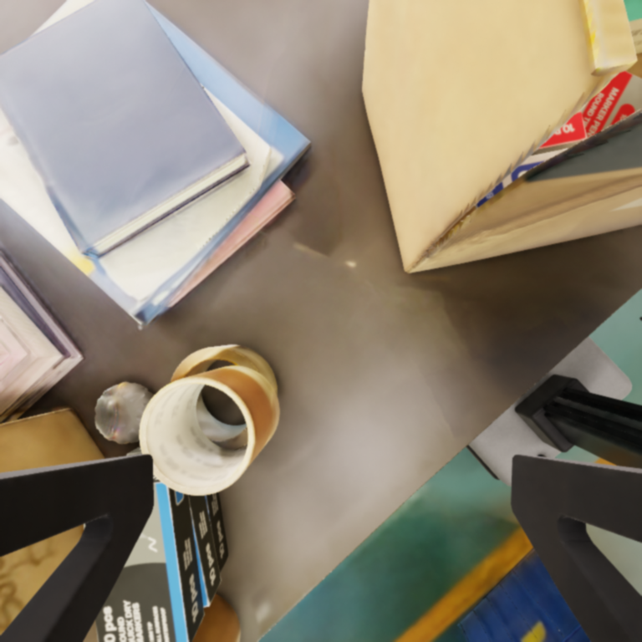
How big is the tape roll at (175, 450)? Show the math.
Real span ≈ 8.5 cm
Edge pixels: (161, 388), (252, 461)
Apparent span = √((252 - 161)² + (461 - 388)²) = 117 px
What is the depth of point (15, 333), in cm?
29.7
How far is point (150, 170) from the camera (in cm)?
28.9
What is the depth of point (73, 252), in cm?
30.1
